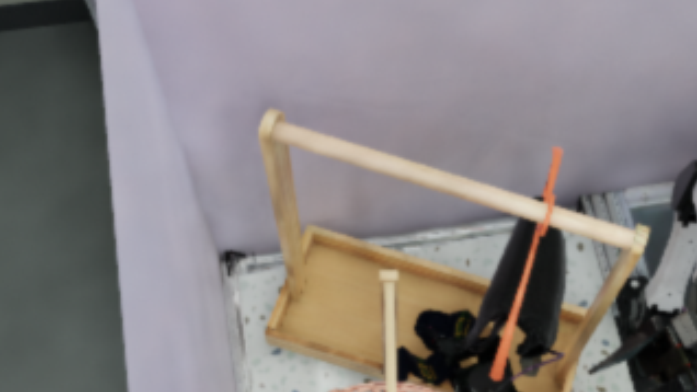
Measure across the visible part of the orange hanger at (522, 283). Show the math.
Physical span ≈ 36.7 cm
Edge pixels: (497, 380), (560, 147)
Apparent span = √((560 − 497)² + (380 − 147)²) = 241 px
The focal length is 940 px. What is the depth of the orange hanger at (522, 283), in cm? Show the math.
Distance = focal length × physical span ÷ apparent span = 940 × 36.7 ÷ 241 = 143.1 cm
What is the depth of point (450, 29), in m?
1.334
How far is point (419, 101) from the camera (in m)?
1.487
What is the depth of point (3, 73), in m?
2.830
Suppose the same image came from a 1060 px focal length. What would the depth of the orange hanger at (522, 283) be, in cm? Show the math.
Distance = focal length × physical span ÷ apparent span = 1060 × 36.7 ÷ 241 = 161.4 cm
